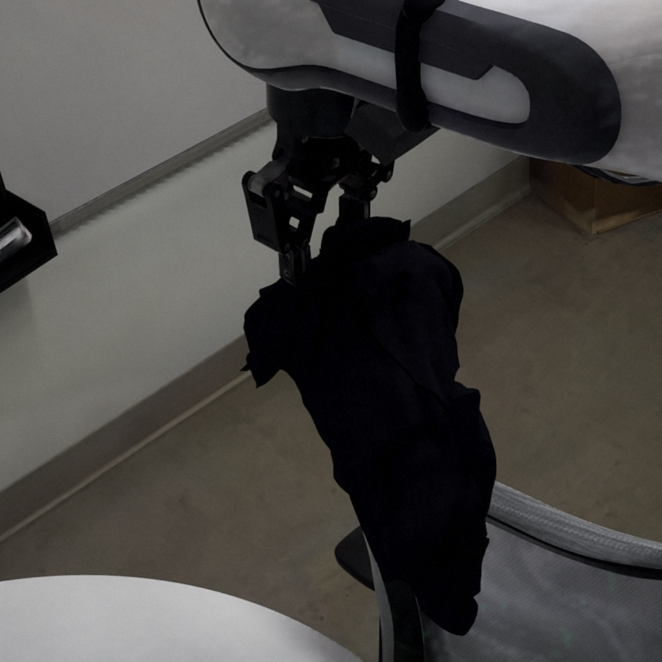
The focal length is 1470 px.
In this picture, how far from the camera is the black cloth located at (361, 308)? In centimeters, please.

Approximately 95.3 centimetres.

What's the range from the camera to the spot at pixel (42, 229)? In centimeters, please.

It's 227.8 centimetres away.

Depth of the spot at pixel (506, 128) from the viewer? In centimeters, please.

Maybe 64.1 centimetres.

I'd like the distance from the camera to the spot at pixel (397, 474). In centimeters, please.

96.0 centimetres or so.

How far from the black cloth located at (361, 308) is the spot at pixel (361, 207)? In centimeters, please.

It comes to 8.7 centimetres.

